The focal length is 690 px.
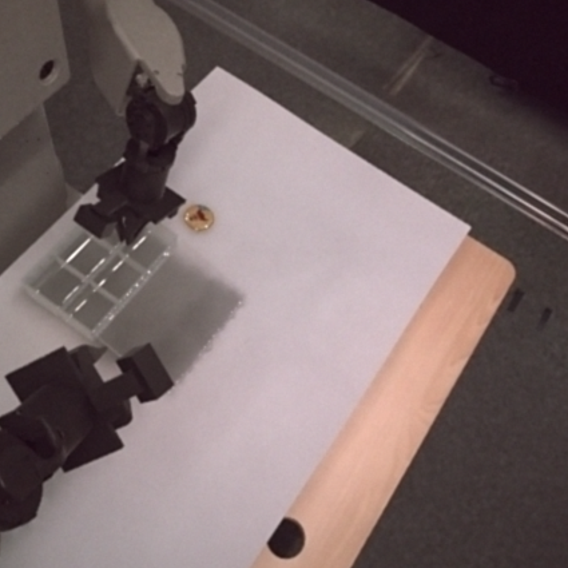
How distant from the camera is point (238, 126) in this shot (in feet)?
3.609

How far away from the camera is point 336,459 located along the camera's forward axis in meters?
0.910

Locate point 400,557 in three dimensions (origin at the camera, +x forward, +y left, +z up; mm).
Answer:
(1444, -242, -570)

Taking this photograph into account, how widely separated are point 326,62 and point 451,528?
1319 millimetres

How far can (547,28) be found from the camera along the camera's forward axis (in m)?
1.870

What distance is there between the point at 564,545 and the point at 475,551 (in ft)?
0.669

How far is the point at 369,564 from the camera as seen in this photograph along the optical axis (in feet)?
4.688

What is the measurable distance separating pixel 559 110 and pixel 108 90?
5.400ft

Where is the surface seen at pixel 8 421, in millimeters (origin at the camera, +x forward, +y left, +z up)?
(526, 212, -106)

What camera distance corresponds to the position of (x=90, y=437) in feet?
1.952

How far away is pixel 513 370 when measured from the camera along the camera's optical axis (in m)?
1.671

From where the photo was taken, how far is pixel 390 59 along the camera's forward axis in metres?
2.069

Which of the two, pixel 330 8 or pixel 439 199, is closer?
pixel 439 199

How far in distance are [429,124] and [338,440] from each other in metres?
1.294

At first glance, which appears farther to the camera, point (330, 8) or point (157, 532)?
point (330, 8)

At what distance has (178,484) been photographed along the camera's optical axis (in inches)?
33.30

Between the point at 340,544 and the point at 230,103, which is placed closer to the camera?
the point at 340,544
